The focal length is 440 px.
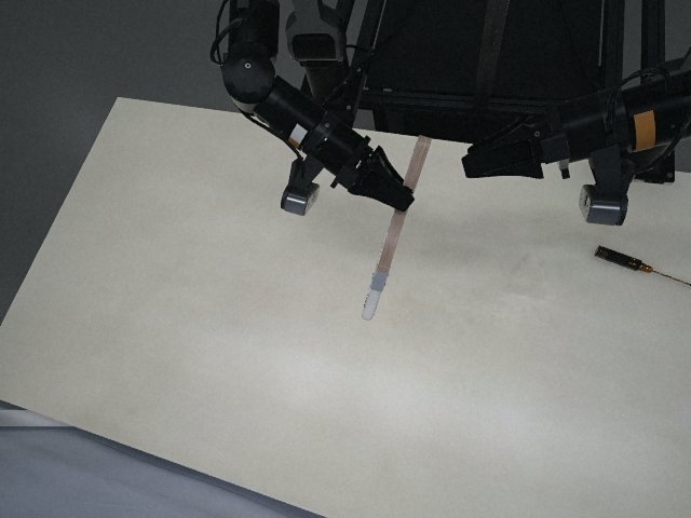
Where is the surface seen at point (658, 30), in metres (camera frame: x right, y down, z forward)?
(0.611, -0.446, 0.869)

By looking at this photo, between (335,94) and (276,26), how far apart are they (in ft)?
1.24

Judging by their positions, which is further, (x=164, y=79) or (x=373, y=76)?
(x=164, y=79)

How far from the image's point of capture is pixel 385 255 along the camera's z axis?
0.55 m

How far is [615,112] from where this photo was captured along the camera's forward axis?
386 mm

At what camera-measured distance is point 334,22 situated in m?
0.74

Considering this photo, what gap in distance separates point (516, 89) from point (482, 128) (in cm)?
30.3

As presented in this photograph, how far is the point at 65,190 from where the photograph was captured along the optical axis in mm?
1961

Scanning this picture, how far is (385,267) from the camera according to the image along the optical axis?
54.0 cm

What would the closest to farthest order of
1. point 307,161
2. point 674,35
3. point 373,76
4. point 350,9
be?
point 307,161, point 373,76, point 350,9, point 674,35

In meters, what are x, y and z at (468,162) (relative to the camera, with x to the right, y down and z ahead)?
(0.120, -0.094, 0.434)

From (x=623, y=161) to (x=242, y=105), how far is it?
404 mm

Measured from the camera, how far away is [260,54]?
490 millimetres

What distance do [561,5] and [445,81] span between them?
0.29m

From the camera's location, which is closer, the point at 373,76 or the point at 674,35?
the point at 373,76

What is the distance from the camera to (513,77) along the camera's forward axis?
91.1 centimetres

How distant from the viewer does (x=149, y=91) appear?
2084mm
